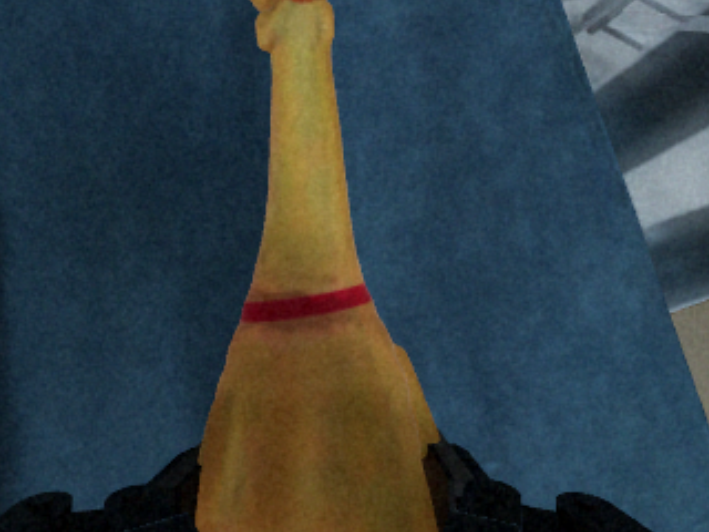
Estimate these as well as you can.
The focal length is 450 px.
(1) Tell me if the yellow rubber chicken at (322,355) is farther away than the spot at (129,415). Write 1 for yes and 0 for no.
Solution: 0
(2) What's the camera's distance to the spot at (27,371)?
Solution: Approximately 253 millimetres.
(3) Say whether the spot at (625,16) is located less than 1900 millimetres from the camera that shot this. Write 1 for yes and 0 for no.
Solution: 1
